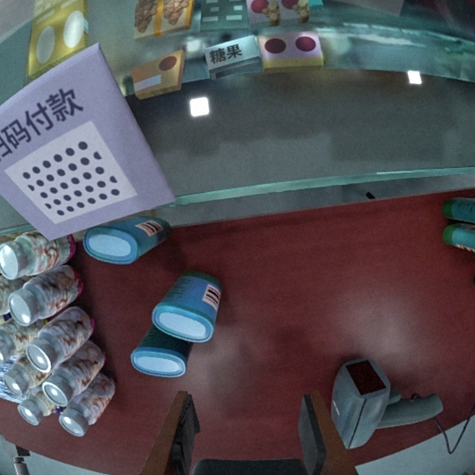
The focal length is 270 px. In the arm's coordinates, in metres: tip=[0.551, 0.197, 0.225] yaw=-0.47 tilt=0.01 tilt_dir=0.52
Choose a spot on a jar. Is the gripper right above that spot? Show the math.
Jar: pixel (49, 287)
Going straight down, the gripper lands at: (246, 304)
Offset right in the picture ≈ -0.164 m
Offset up in the picture ≈ 0.028 m
Picture right, in the arm's axes = (cos(yaw), sin(yaw)) = (cos(-0.47), sin(-0.47)) = (0.892, -0.453)
Picture up, in the arm's axes = (-sin(yaw), cos(yaw)) = (0.453, 0.892)
Move = offset right · picture right + offset up · picture up = -0.164 · (0.892, -0.453) + 0.028 · (0.453, 0.892) = (-0.134, 0.099) m
New position = tip + move = (0.551, 0.197) + (-0.134, 0.099) = (0.417, 0.296) m
Length of the move = √((-0.134)² + 0.099²) = 0.167 m
Lined up (within 0.02 m)? 0.167 ≥ 0.02, so no
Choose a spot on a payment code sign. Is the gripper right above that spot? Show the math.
Payment code sign: pixel (89, 166)
Going straight down, the gripper lands at: (246, 304)
Offset right in the picture ≈ -0.070 m
Offset up in the picture ≈ 0.114 m
Picture right, in the arm's axes = (cos(yaw), sin(yaw)) = (cos(-0.47), sin(-0.47)) = (0.892, -0.453)
Picture up, in the arm's axes = (-sin(yaw), cos(yaw)) = (0.453, 0.892)
Move = offset right · picture right + offset up · picture up = -0.070 · (0.892, -0.453) + 0.114 · (0.453, 0.892) = (-0.011, 0.133) m
New position = tip + move = (0.551, 0.197) + (-0.011, 0.133) = (0.540, 0.330) m
Length of the move = √((-0.011)² + 0.133²) = 0.133 m
Lined up (within 0.02 m)? 0.133 ≥ 0.02, so no
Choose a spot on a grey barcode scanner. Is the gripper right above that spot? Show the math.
Grey barcode scanner: pixel (358, 392)
Going straight down, the gripper lands at: (246, 304)
Offset right in the picture ≈ 0.097 m
Offset up in the picture ≈ -0.070 m
Picture right, in the arm's axes = (cos(yaw), sin(yaw)) = (cos(-0.47), sin(-0.47)) = (0.892, -0.453)
Picture up, in the arm's axes = (-sin(yaw), cos(yaw)) = (0.453, 0.892)
Move = offset right · picture right + offset up · picture up = 0.097 · (0.892, -0.453) + (-0.070) · (0.453, 0.892) = (0.055, -0.106) m
New position = tip + move = (0.551, 0.197) + (0.055, -0.106) = (0.606, 0.091) m
Length of the move = √(0.055² + (-0.106)²) = 0.119 m
Lined up (within 0.02 m)? 0.119 ≥ 0.02, so no
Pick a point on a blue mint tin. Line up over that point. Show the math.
Blue mint tin: pixel (462, 209)
Going straight down, the gripper lands at: (246, 304)
Offset right in the picture ≈ 0.198 m
Offset up in the picture ≈ 0.089 m
Picture right, in the arm's axes = (cos(yaw), sin(yaw)) = (cos(-0.47), sin(-0.47)) = (0.892, -0.453)
Picture up, in the arm's axes = (-sin(yaw), cos(yaw)) = (0.453, 0.892)
Move = offset right · picture right + offset up · picture up = 0.198 · (0.892, -0.453) + 0.089 · (0.453, 0.892) = (0.217, -0.010) m
New position = tip + move = (0.551, 0.197) + (0.217, -0.010) = (0.768, 0.187) m
Length of the move = √(0.217² + (-0.010)²) = 0.217 m
Lined up already (within 0.02 m)? 0.217 ≥ 0.02, so no
